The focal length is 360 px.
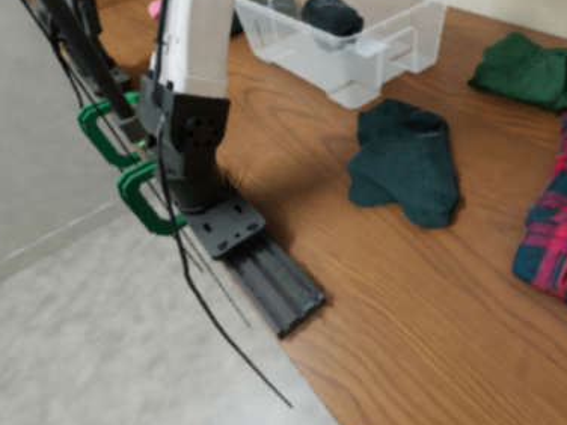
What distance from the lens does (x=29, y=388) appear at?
1.300 meters

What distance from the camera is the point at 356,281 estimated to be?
400 mm

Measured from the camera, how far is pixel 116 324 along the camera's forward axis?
1.362 m

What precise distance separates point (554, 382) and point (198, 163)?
405 millimetres

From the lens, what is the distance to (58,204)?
5.123ft

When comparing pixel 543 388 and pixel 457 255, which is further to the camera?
pixel 457 255

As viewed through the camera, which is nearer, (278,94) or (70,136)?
(278,94)

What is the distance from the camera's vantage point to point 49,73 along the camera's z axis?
1.296 m

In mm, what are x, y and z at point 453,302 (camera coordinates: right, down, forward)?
(183, 95, 352)

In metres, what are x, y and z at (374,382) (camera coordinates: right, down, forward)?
(0.090, 0.157, 0.330)

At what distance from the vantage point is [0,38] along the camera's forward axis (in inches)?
47.04

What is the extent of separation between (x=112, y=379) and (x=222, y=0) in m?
1.203

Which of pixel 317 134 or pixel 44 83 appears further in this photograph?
pixel 44 83

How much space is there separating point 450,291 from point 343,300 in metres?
0.117

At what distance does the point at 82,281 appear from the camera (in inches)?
60.14

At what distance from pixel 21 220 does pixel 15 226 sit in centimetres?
2.8

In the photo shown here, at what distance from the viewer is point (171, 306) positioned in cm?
135.0
